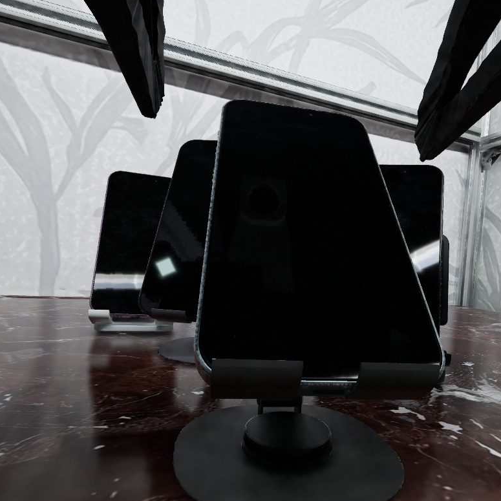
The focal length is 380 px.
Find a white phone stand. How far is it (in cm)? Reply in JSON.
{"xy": [105, 322], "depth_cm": 32.0}
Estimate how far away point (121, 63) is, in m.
0.102
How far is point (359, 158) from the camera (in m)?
0.168
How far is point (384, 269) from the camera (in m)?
0.126
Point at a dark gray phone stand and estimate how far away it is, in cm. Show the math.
Location: (240, 445)
Opposite edges: (176, 439), (388, 444)
Apparent size = √((388 − 176)² + (444 − 439)²) = 212 px
True size ≈ 8.4 cm
Distance from the camera = focal length × true size ÷ apparent size = 380 × 8.4 ÷ 212 = 15.1 cm
